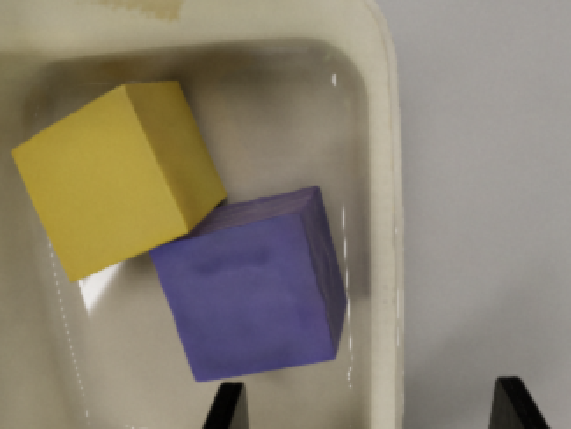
Q1. From where this photo was taken, how far away is point (445,79), in cm?
A1. 23.3

Q2. Camera-to-yellow block seen at (93,192) range, in cm?
A2. 20.1

Q3. Looking at this photo, what's the depth of the purple cube seen at (269,271), in cm?
A3. 19.9

Q4. Straight-line distance, the yellow block seen at (93,192) to the purple cube seen at (269,271), in cm?
A4. 7.4

Q5. Estimate, in the real 3D scene, the distance from point (526,278) to point (466,136). Give it in cm.
A5. 7.8

Q6. How do point (568,217) and point (90,199) compare, which is closer to the camera?
A6. point (90,199)

